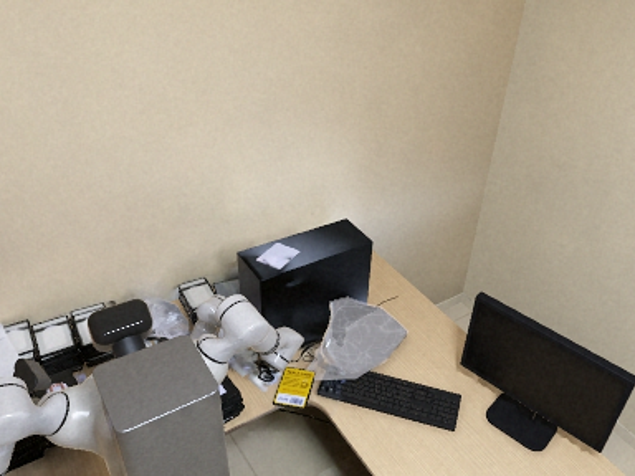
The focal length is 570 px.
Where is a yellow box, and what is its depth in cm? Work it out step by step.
Pixel: (295, 387)
Endpoints: (279, 383), (310, 394)
Size in the image = √((310 - 279)² + (394 - 383)²) = 33 px
Real size ≈ 10.4 cm
Depth = focal length × real size / size in the image = 570 × 10.4 / 33 = 179.6 cm
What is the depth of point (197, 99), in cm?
175.6
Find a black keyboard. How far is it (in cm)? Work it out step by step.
Pixel: (402, 399)
Endpoints: (331, 380), (457, 413)
Size in the image = √((457 - 331)² + (413 - 380)²) = 130 px
Real size ≈ 40.3 cm
Depth = focal length × real size / size in the image = 570 × 40.3 / 130 = 176.7 cm
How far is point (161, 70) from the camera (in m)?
1.65
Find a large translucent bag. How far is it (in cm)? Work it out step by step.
Pixel: (364, 336)
Endpoints: (347, 378), (373, 304)
Size in the image = √((373 - 347)² + (378 - 304)²) = 78 px
Real size ≈ 25.9 cm
Depth = focal length × real size / size in the image = 570 × 25.9 / 78 = 189.3 cm
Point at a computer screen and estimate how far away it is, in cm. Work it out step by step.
Pixel: (572, 387)
Endpoints: (463, 347), (613, 429)
Size in the image = √((613 - 463)² + (429 - 347)²) = 171 px
Real size ≈ 47.0 cm
Depth = focal length × real size / size in the image = 570 × 47.0 / 171 = 156.7 cm
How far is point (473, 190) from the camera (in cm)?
286.6
